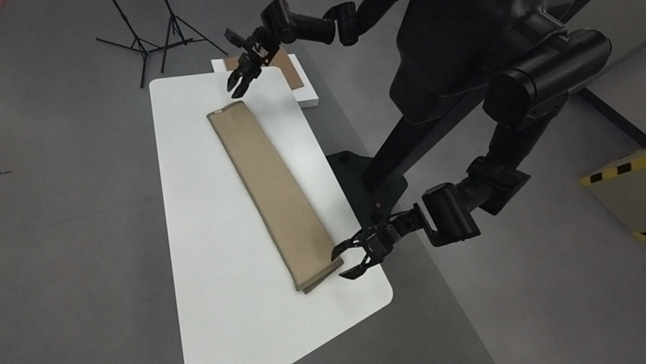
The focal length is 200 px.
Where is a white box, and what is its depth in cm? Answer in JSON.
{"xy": [303, 96], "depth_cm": 194.7}
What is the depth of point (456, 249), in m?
1.57
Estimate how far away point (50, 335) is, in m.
1.03
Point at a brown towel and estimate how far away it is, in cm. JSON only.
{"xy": [314, 251], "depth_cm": 64.9}
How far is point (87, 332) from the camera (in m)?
1.06
